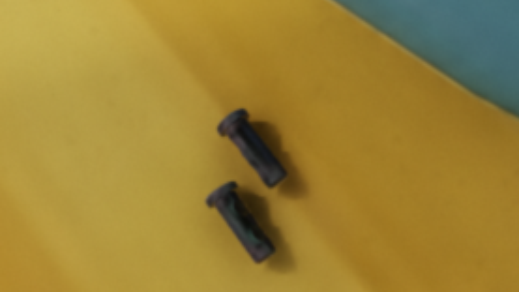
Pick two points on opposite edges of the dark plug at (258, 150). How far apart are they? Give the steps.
True size ~ 1.7 cm
Endpoints: (227, 116), (284, 179)
Size in pixels = sqrt((284 - 227)**2 + (179 - 116)**2) = 85 px
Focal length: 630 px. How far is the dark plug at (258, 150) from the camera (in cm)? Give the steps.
Distance from the camera = focal length * true size / size in pixels = 630 * 1.7 / 85 = 12.6 cm
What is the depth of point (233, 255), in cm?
12.9
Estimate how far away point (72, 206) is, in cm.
13.1
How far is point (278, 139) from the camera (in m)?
0.133
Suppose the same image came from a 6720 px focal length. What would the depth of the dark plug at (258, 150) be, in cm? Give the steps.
Distance from the camera = focal length * true size / size in pixels = 6720 * 1.7 / 85 = 134.4 cm
